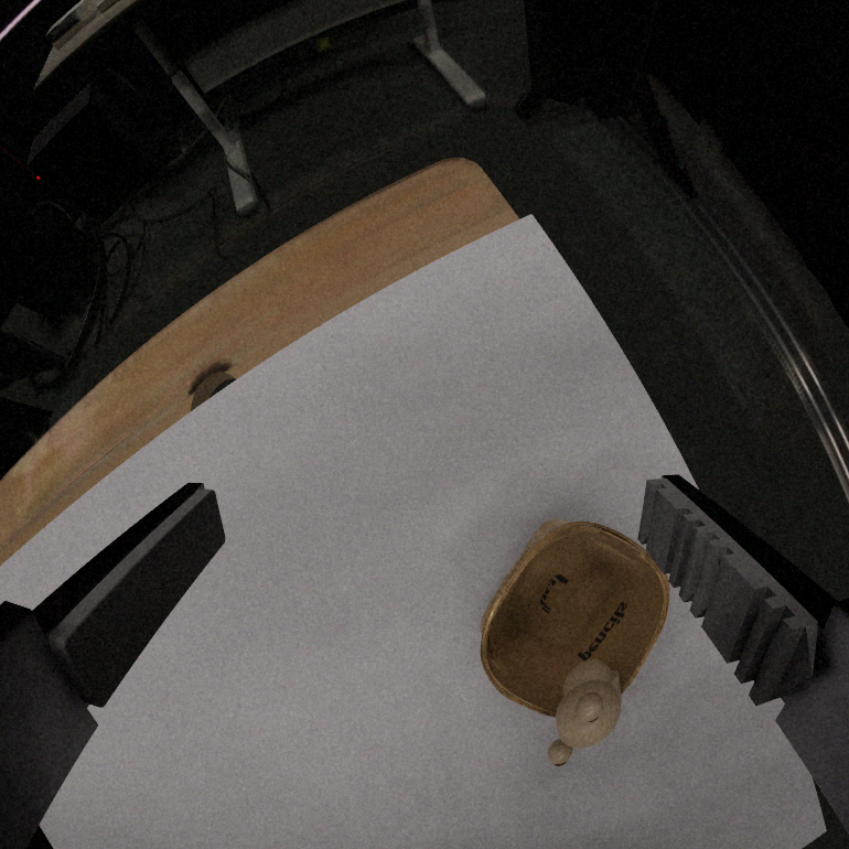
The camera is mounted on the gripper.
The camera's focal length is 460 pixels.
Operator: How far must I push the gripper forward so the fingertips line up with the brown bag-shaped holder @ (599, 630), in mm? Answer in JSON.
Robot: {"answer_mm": 93}
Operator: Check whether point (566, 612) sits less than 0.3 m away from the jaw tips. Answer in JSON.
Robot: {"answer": true}
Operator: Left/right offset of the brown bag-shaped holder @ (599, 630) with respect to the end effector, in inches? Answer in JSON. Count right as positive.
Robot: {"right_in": 2.9}
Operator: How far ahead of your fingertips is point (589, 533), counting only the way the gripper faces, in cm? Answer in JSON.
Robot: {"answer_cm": 7.2}
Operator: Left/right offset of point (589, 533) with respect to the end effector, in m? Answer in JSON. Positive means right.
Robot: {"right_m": 0.054}
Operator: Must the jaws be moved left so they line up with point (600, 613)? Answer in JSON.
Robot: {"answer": false}
